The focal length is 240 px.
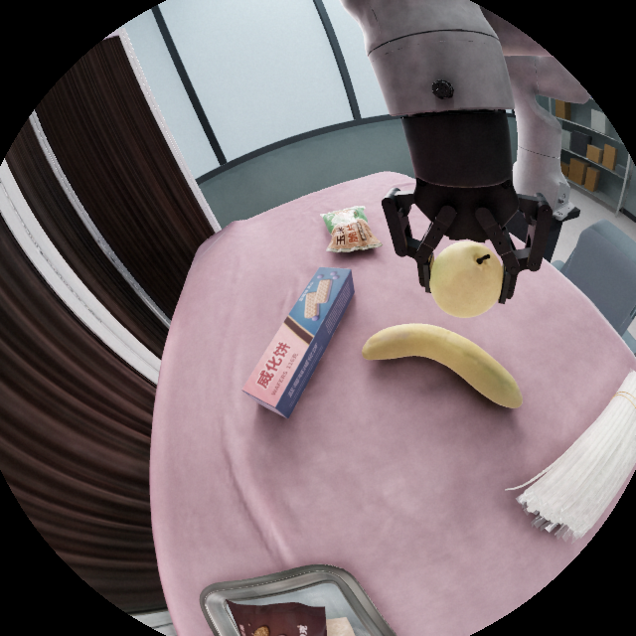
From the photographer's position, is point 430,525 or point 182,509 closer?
point 430,525

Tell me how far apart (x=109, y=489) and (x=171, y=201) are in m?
0.825

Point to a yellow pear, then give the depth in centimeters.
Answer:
[457, 272], 17.2 centimeters

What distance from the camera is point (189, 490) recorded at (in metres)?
0.222

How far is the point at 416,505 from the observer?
0.165 meters

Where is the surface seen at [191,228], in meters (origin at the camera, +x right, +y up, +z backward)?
(-0.462, 0.328, -0.760)

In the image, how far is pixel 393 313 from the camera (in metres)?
0.322

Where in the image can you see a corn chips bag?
[346, 228]

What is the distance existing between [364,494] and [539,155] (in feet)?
2.183

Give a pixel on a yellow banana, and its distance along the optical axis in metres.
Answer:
(496, 391), 0.185 metres

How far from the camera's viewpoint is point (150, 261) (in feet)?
2.132

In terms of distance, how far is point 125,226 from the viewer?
544mm

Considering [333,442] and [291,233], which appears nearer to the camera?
[333,442]

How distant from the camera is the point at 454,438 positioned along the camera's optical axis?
0.196 metres

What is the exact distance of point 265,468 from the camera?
228 millimetres

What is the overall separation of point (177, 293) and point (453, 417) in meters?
0.870

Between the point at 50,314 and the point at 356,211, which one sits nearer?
the point at 50,314

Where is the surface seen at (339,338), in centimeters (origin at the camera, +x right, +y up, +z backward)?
(2.8, -2.7, -32.1)

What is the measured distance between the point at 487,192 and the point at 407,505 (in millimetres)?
267

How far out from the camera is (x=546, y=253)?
426mm
